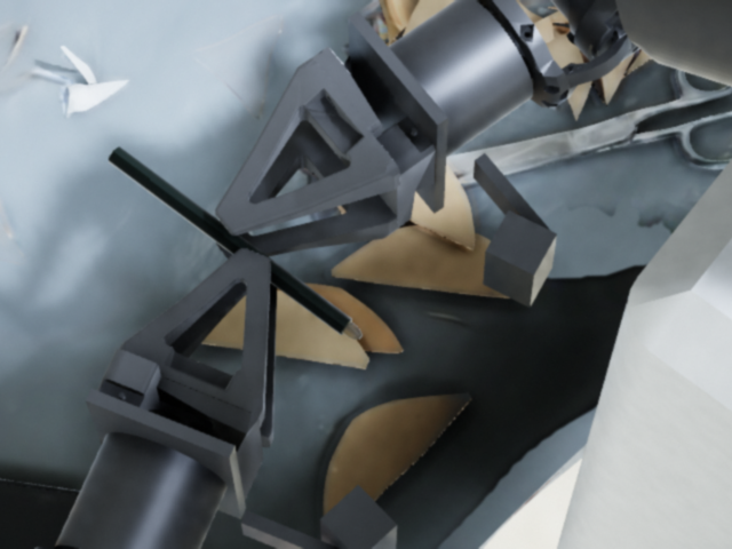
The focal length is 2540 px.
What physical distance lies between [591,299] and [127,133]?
0.256m

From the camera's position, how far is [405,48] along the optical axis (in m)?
1.145

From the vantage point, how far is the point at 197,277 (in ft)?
4.242

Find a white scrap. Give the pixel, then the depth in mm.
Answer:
[78, 101], 1322 mm

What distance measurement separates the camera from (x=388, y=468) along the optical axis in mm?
1254

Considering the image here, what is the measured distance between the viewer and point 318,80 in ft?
3.675

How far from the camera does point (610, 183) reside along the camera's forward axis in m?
1.311

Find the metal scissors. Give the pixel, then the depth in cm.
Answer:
(596, 140), 131.3 cm

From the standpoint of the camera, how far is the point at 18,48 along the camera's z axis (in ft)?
4.389

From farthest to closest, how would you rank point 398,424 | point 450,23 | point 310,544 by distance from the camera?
point 398,424 > point 450,23 > point 310,544

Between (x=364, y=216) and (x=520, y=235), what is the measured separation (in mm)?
85

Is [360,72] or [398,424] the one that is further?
[398,424]

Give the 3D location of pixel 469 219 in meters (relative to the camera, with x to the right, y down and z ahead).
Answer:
(0.053, -0.028, 1.298)

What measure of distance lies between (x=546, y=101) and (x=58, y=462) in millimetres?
306

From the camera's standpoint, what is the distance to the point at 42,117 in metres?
1.324

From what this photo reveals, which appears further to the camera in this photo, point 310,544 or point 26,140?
point 26,140

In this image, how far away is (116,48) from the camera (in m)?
1.338

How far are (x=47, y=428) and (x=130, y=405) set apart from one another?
0.730 feet

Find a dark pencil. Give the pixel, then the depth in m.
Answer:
(159, 188), 1.136 m

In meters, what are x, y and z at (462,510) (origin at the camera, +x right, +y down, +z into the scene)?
(0.048, 0.116, 1.250)
